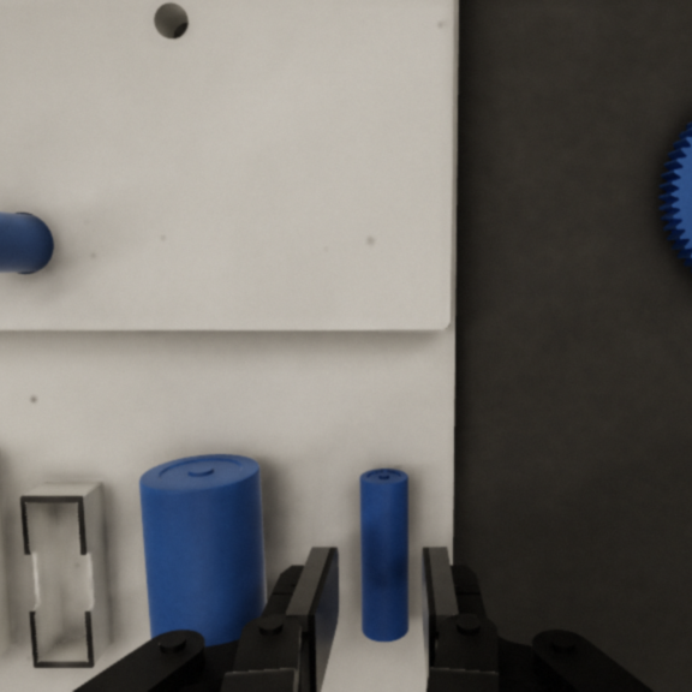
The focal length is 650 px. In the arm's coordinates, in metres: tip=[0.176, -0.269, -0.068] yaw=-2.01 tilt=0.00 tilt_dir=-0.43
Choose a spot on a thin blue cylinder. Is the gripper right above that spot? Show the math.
Thin blue cylinder: at (387, 547)
Spot straight below the gripper: (382, 560)
Error right in the image ~ 0.001 m
Error up in the image ~ 0.004 m
Image right, in the arm's axes = (cos(yaw), sin(yaw)) = (cos(-2.01), sin(-2.01)) = (-0.425, -0.905)
Image up, in the arm's axes = (-sin(yaw), cos(yaw)) = (0.905, -0.425)
Move = error right * image right + error up * image up = 0.001 * (-0.425, -0.905) + 0.004 * (0.905, -0.425) = (0.003, -0.003) m
Goal = tip + move = (0.176, -0.269) + (0.003, -0.003) = (0.179, -0.272) m
Length of the move = sqrt(0.003**2 + (-0.003)**2) = 0.004 m
Lined up (within 0.02 m)? 0.004 < 0.02, so yes
